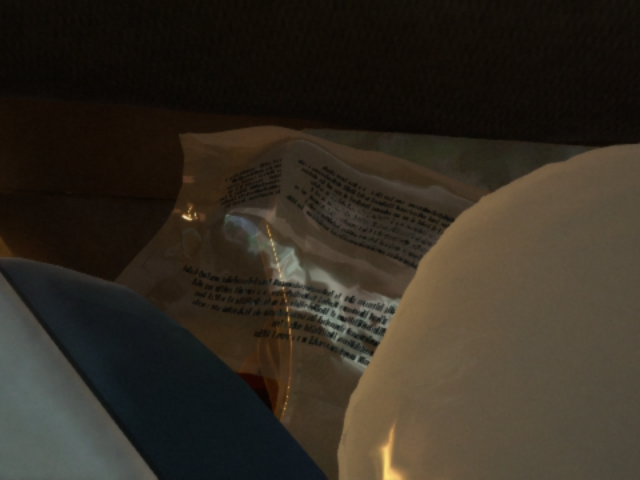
camera-to-spot at pixel x=211, y=7 distance	13.9 inches
camera-to-spot at pixel x=203, y=31 distance	14.2 inches
distance from camera to the spot at pixel x=43, y=327	5.8 inches
the spot at pixel x=148, y=0 depth estimate	13.8 inches
camera range to the spot at pixel x=164, y=383	5.8 inches
nearer of the spot at pixel x=55, y=468 and the spot at pixel x=139, y=3	the spot at pixel x=55, y=468
